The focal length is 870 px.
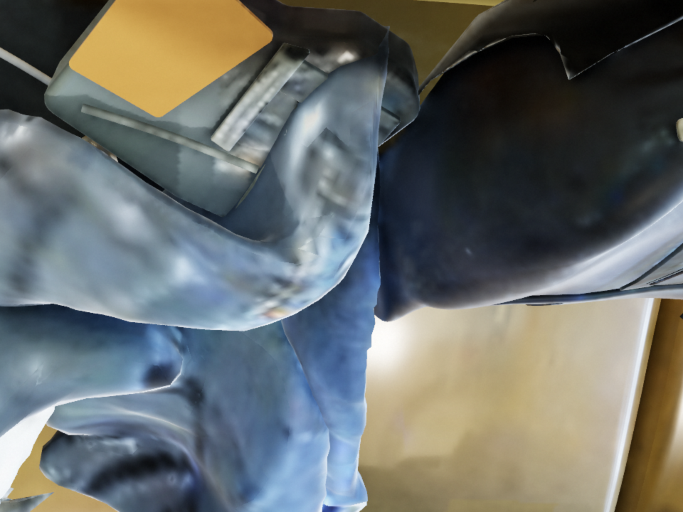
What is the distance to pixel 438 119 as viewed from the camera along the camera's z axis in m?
0.356

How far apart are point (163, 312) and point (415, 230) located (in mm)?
118

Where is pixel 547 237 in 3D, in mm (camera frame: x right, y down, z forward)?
(70, -6, 301)

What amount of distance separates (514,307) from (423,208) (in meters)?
0.333

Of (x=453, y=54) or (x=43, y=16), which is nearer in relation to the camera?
(x=453, y=54)

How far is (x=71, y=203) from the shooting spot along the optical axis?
364 millimetres

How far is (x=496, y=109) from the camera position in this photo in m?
0.317

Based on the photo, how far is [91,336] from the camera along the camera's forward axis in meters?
0.443

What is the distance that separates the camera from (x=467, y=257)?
13.66 inches

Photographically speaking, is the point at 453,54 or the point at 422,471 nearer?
the point at 453,54

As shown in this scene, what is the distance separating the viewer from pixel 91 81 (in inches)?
14.25

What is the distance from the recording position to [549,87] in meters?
0.297

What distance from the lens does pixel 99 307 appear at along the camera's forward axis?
0.407m

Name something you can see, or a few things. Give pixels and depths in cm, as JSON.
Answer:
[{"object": "blue denim clothing", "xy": [272, 313], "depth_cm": 37.8}]

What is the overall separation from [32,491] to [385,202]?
19.57 inches

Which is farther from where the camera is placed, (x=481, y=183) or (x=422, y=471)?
(x=422, y=471)

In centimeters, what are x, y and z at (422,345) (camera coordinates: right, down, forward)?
(6.4, 7.0, 68.6)

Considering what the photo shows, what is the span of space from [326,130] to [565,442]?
0.493 metres
